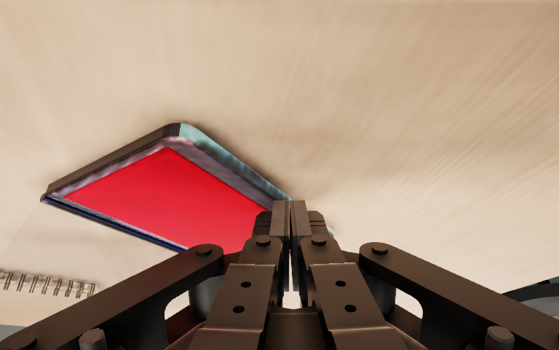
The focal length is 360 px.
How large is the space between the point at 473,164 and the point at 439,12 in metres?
0.081

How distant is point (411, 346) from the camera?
7.3 centimetres

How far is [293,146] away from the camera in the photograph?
13.7 cm

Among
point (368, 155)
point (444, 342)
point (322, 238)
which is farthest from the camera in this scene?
point (368, 155)

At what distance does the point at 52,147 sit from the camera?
13.8cm

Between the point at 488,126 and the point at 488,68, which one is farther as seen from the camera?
the point at 488,126

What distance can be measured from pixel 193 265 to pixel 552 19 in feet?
0.377

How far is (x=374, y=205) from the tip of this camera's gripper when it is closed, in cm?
5.3

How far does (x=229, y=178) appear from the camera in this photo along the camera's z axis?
0.143m

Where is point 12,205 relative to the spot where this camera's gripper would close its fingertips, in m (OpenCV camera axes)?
(-0.140, -0.007, 0.028)

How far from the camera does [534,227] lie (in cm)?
20.5

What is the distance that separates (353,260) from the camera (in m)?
0.113

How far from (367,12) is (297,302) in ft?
1.111

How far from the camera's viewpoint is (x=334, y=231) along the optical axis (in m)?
0.211

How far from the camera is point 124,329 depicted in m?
0.084

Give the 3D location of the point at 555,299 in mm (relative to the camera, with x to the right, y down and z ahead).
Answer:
(1205, 542, 1555)

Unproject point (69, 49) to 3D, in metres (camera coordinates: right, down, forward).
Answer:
(-0.058, -0.035, 0.099)

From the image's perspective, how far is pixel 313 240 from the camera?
11.2 centimetres

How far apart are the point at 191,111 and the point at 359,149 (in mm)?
65

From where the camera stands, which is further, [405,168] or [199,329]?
[405,168]

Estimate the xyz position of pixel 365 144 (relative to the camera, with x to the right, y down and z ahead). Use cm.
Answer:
(3.3, -1.2, 13.6)

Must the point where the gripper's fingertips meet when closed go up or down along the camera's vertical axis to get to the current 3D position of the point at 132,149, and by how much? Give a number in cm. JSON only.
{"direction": "up", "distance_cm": 3.2}

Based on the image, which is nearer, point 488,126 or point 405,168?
point 488,126

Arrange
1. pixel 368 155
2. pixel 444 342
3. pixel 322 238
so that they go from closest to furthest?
pixel 444 342 < pixel 322 238 < pixel 368 155

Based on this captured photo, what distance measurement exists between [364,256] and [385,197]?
74 mm

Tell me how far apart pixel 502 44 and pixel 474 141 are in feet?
0.151

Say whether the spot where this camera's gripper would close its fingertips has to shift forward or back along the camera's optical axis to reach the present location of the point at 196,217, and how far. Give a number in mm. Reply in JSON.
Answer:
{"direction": "forward", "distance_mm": 21}
